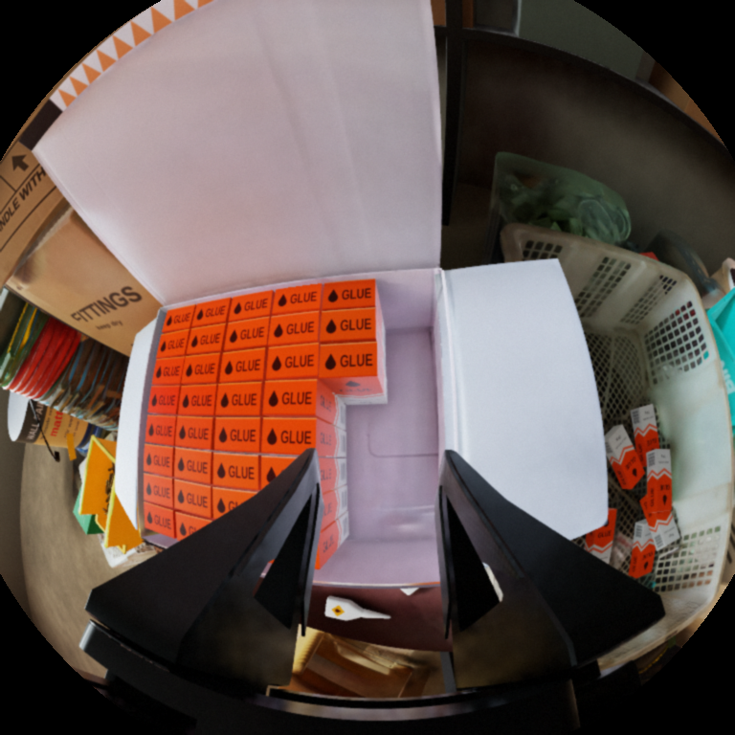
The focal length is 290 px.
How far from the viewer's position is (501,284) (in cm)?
17.7

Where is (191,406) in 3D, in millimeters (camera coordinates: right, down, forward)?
(-132, 29, 189)

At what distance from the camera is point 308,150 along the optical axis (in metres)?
0.119

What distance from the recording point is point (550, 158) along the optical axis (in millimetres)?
608

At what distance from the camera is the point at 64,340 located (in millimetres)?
303

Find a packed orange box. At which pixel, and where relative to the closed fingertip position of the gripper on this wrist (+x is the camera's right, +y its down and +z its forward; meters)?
(225, 467), offset (-0.099, 0.034, 0.076)

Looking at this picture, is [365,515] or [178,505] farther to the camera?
[365,515]

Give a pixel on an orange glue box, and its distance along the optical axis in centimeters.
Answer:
(352, 366), 18.2 centimeters

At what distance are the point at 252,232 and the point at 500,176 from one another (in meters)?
0.504

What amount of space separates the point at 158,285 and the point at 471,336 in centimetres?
25.5

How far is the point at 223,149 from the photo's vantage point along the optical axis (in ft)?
0.363

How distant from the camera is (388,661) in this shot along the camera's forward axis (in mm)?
444

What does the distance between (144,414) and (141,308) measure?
5.78 inches

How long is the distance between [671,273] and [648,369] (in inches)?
6.84

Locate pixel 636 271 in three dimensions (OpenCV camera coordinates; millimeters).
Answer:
(369, -132, 260)

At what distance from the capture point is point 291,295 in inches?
8.09

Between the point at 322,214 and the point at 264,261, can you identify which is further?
the point at 264,261

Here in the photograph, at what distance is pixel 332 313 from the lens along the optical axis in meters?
0.196

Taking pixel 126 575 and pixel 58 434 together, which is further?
pixel 58 434
